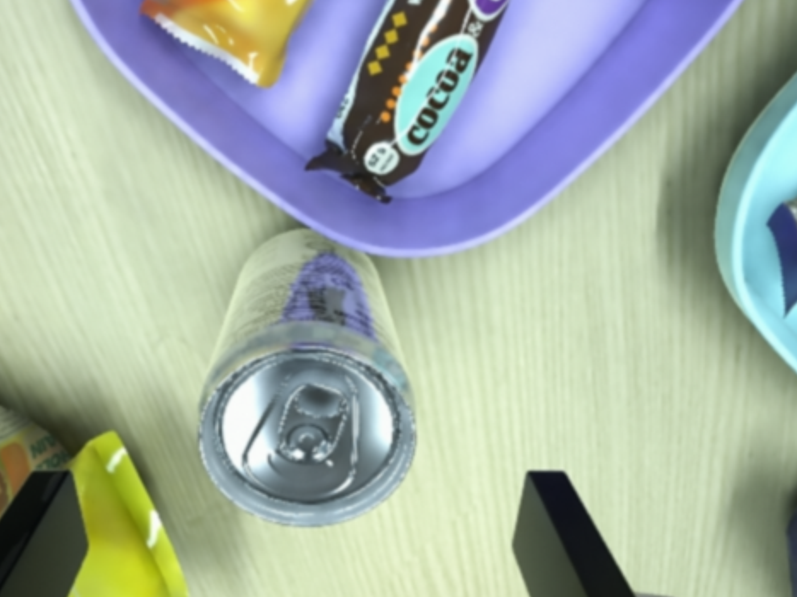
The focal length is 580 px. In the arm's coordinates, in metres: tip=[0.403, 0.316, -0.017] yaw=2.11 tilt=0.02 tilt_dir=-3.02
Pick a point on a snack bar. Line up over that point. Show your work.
Snack bar: pixel (401, 65)
Spot straight below the gripper: (301, 422)
Gap right in the image ≈ 0.030 m
Gap up in the image ≈ 0.079 m
Image right, in the arm's axes = (cos(yaw), sin(yaw)) = (cos(2.11), sin(2.11)) = (-0.513, 0.858)
Image up, in the arm's axes = (-sin(yaw), cos(yaw)) = (-0.858, -0.513)
Move = gap right × image right + gap up × image up = 0.030 × (-0.513, 0.858) + 0.079 × (-0.858, -0.513) = (-0.083, -0.015) m
New position = tip + move = (0.403, 0.316) + (-0.083, -0.015) = (0.320, 0.301) m
Length of the move = √((-0.083)² + (-0.015)²) = 0.084 m
Lined up to begin with (within 0.02 m)? 0.084 ≥ 0.02, so no
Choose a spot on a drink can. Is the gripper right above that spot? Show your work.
Drink can: pixel (316, 326)
Spot straight below the gripper: (301, 422)
Gap right in the image ≈ 0.003 m
Gap up in the image ≈ 0.023 m
Image right, in the arm's axes = (cos(yaw), sin(yaw)) = (cos(2.11), sin(2.11)) = (-0.513, 0.858)
Image up, in the arm's axes = (-sin(yaw), cos(yaw)) = (-0.858, -0.513)
Move = gap right × image right + gap up × image up = 0.003 × (-0.513, 0.858) + 0.023 × (-0.858, -0.513) = (-0.021, -0.009) m
New position = tip + move = (0.403, 0.316) + (-0.021, -0.009) = (0.382, 0.307) m
Length of the move = √((-0.021)² + (-0.009)²) = 0.023 m
Lined up (within 0.02 m)? 0.023 ≥ 0.02, so no
